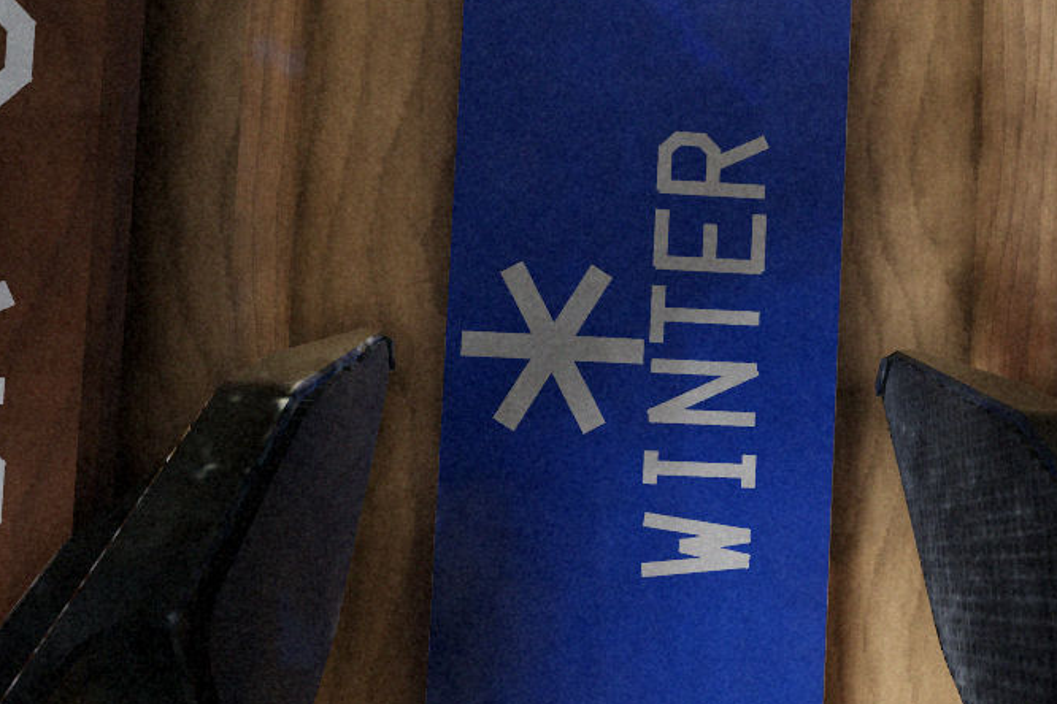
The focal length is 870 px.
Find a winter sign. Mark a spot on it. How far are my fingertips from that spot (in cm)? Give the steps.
Where the fingertips would meet: at (634, 361), depth ≈ 10.4 cm
Winter sign: at (678, 259), depth ≈ 10.6 cm
Ahead = object depth - fingertip depth = 10.6 - 10.4 = 0.2 cm
Right of the fingertips ≈ 0.6 cm
Down from the fingertips ≈ -1.2 cm
Distance = √(ahead² + right² + down²) = √(0.2² + 0.6² + (-1.2)²) = 1.4 cm
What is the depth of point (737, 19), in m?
0.108
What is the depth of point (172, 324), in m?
0.089
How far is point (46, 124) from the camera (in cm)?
6.9
